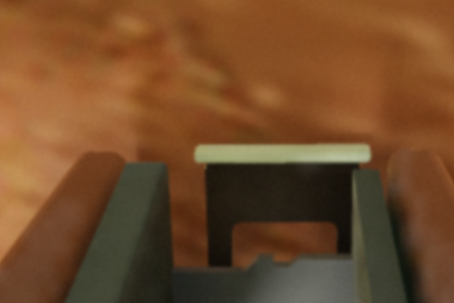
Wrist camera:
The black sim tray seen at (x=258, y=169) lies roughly 0.011 m from the fingertips.
